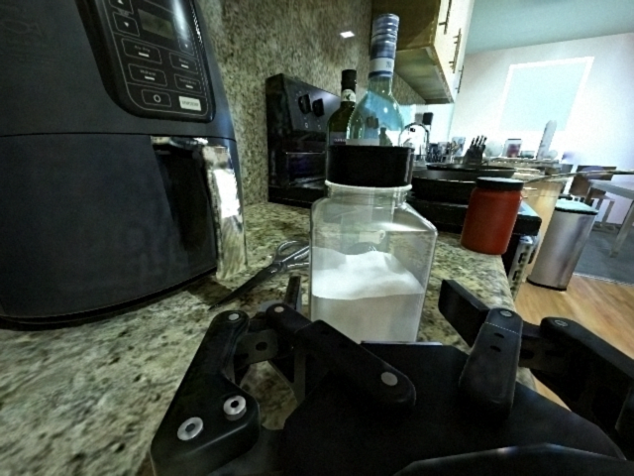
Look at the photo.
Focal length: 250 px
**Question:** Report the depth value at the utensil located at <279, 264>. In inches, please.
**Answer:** About 13.9in.

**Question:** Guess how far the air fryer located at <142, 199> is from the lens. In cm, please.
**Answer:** Maybe 22.2cm.

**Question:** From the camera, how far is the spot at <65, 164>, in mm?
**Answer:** Its depth is about 186mm.

